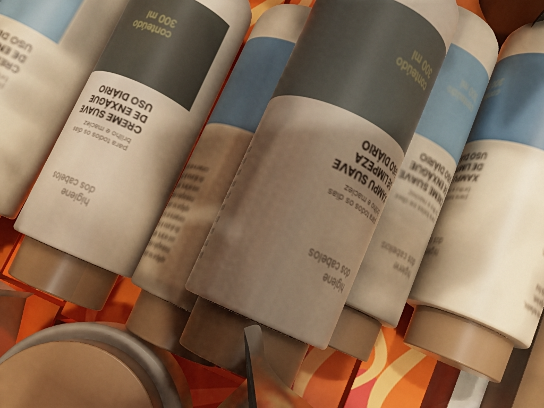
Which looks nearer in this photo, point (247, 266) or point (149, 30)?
point (247, 266)

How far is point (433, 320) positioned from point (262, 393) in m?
0.164

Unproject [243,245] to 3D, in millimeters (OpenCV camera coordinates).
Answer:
(-10, 14, 210)

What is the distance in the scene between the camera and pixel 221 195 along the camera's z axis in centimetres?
26.0

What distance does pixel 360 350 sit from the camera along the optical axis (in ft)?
0.859

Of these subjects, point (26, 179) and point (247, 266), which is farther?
point (26, 179)

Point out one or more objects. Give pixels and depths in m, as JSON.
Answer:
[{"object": "dark gray band bottle", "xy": [297, 215], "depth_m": 0.209}]

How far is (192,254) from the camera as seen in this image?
0.839 feet

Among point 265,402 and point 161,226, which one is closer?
point 265,402

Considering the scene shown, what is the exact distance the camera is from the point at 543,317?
27.6 cm

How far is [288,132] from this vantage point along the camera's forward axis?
0.718ft

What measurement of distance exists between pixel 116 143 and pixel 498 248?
0.169 metres

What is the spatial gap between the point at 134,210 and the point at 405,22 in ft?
0.449

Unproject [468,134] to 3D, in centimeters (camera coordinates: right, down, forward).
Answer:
(9.2, -3.3, 28.6)

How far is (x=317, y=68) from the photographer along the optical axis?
22.3 centimetres

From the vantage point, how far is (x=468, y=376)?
30.5 cm

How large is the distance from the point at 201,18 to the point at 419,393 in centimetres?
20.8

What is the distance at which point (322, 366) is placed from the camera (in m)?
0.304
